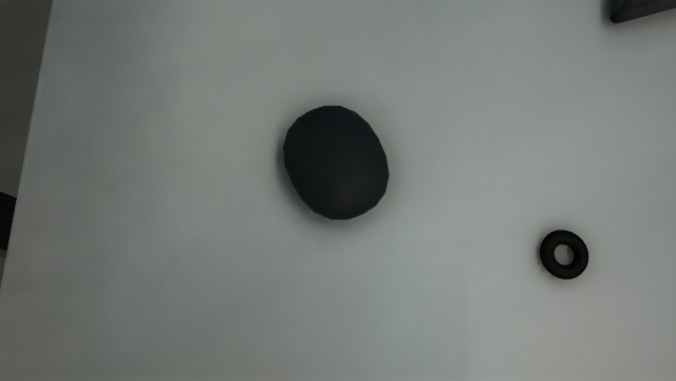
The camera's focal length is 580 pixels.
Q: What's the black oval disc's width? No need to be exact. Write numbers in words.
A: Five centimetres
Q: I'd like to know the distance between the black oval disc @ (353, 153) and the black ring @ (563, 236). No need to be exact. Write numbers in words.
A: Twelve centimetres
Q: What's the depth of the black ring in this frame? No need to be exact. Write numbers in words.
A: Twenty-nine centimetres
